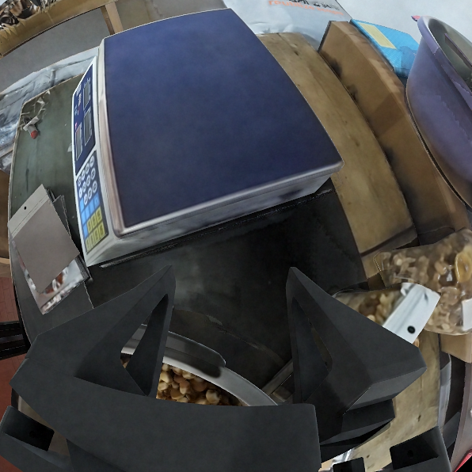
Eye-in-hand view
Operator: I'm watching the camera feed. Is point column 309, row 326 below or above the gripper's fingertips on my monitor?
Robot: below
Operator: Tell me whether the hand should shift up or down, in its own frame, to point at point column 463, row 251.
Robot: down
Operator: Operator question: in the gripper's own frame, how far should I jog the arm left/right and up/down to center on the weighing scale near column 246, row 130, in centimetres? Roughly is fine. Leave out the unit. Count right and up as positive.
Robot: [1, 5]
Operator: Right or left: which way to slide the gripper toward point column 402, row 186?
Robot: right
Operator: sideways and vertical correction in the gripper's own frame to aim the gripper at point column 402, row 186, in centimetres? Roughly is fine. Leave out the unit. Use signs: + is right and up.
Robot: [31, -3]
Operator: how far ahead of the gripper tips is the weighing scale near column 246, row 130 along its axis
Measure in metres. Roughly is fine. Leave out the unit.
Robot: 0.15
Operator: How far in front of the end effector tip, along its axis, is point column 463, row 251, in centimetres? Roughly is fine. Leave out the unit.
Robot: 7
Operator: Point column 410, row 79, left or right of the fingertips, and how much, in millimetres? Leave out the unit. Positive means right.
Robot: 291
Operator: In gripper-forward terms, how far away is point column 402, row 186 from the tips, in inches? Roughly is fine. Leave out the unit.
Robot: 10
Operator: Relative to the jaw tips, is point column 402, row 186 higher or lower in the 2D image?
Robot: higher
